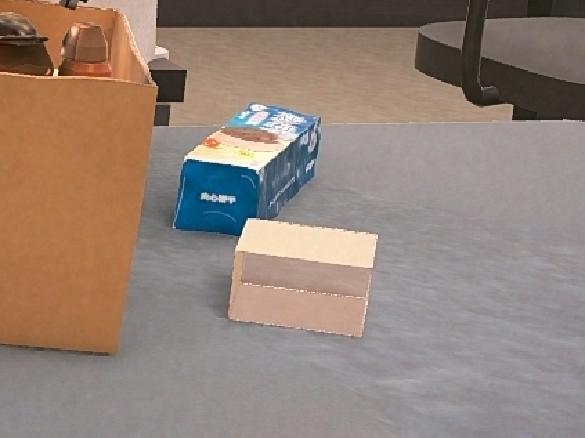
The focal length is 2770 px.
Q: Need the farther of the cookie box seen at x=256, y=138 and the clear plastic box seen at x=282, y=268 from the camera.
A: the cookie box
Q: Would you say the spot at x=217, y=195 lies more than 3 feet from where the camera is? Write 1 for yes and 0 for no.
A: 1
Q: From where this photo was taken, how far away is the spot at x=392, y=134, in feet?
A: roughly 7.2 feet
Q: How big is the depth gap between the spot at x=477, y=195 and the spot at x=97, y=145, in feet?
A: roughly 1.6 feet
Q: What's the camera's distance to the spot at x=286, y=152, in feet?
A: roughly 6.2 feet
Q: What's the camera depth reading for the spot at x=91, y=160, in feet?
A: roughly 5.0 feet
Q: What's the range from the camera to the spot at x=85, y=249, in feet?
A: roughly 5.0 feet
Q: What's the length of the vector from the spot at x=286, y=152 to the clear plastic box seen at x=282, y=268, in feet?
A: roughly 0.9 feet
